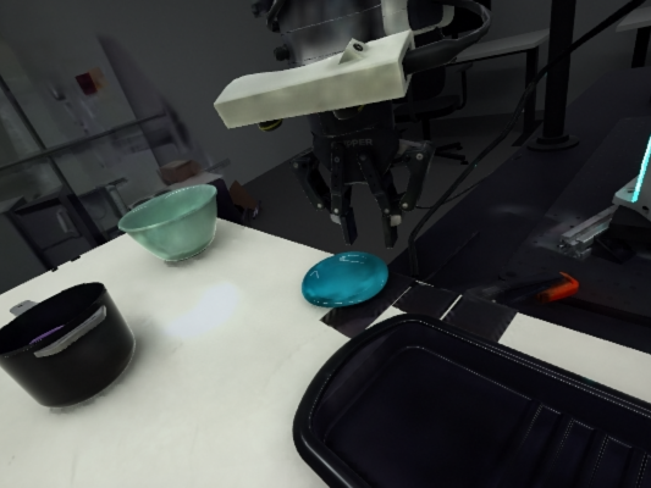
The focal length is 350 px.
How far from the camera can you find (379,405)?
26.9 centimetres

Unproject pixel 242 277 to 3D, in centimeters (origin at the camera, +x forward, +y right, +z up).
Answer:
(48.4, -11.9, -4.8)

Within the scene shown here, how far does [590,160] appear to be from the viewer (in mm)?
616

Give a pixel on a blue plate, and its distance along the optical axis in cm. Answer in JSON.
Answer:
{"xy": [327, 275], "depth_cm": 43.7}

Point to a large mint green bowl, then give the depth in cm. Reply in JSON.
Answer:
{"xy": [194, 223], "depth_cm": 52.7}

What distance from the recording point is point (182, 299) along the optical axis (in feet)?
1.539

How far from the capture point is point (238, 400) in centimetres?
30.3

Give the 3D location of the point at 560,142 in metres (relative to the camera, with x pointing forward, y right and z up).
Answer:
(0.712, 0.462, 0.202)

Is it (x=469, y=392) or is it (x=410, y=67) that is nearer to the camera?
(x=410, y=67)

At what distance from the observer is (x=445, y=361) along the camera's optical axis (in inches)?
11.49

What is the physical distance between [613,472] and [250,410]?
0.243m

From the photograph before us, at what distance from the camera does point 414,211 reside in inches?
86.82

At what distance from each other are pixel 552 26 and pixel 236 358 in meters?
0.758

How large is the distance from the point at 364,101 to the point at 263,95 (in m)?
0.066

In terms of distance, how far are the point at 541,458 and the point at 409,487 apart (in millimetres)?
81

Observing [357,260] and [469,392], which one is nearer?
[469,392]

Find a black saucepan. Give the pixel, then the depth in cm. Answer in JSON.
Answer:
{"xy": [78, 376], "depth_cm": 32.3}

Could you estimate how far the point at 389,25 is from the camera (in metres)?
0.249

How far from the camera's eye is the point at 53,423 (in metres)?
0.325
